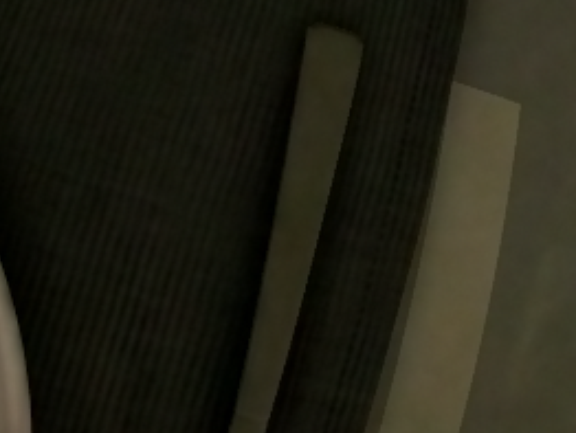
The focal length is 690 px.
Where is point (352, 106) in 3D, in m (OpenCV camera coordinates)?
(0.017, -0.029, 0.181)

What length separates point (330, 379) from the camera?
0.174 metres

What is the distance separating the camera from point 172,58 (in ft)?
0.560

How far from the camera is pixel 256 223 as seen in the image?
0.567 ft

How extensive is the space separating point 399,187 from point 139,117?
0.071 meters

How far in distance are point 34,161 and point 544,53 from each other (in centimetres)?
15.4

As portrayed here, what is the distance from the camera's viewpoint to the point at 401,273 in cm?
18.1

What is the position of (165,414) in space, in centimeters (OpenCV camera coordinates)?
(-2.9, 4.9, 16.4)

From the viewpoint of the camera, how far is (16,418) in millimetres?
131

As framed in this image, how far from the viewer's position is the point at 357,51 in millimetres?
179

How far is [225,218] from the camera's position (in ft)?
0.561

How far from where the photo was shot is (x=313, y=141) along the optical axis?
0.172 metres

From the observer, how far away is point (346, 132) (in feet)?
0.592

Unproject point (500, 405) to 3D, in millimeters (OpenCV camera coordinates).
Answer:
(61, 55, 189)
